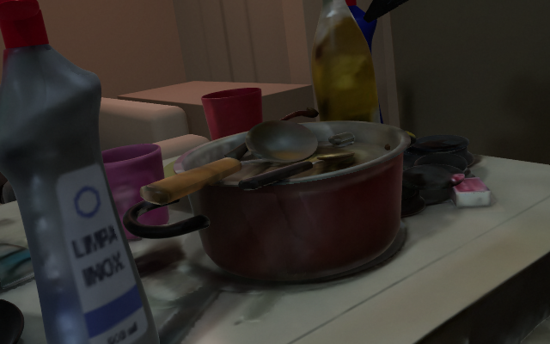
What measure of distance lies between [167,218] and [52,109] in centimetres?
32.9

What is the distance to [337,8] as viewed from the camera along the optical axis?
61.6cm

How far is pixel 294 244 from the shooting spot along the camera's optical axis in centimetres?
42.6

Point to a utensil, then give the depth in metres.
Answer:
[308,111], 0.646 metres

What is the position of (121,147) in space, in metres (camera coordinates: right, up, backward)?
(-0.187, 0.030, -0.636)

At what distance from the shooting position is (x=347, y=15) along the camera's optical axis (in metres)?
0.62

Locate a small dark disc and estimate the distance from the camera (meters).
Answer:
(424, 173), 0.609 meters

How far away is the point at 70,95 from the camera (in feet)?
1.00

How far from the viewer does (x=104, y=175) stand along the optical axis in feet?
1.09

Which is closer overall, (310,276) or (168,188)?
(168,188)

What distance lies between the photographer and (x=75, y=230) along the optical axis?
0.31 meters

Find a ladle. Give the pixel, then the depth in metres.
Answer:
[295,138], 0.585 metres

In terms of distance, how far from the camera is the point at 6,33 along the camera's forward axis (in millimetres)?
294

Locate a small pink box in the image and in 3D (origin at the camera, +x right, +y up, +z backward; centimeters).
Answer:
(465, 190), at (20.5, -2.0, -56.3)

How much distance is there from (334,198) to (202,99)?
1.109 feet

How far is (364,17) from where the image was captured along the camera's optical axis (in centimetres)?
71.7

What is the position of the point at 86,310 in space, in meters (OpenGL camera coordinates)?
(-0.117, -0.086, -0.323)

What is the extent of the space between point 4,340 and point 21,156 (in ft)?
0.59

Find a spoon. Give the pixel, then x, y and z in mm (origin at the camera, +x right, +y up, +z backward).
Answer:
(274, 176), at (0, -3, -382)

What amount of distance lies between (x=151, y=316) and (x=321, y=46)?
38.3 cm

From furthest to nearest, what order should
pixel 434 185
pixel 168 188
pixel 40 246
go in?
1. pixel 434 185
2. pixel 168 188
3. pixel 40 246

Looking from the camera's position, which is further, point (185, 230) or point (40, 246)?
point (185, 230)
